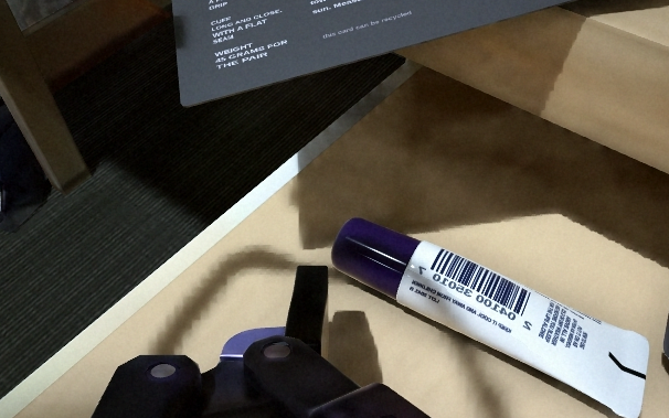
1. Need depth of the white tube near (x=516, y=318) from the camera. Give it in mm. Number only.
158
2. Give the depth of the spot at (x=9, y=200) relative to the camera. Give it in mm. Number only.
1084
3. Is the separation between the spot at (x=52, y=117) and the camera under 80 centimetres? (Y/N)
N
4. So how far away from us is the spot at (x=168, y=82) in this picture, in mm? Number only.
1307
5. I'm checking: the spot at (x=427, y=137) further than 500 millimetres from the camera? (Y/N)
N
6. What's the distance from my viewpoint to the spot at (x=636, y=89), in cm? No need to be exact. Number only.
14
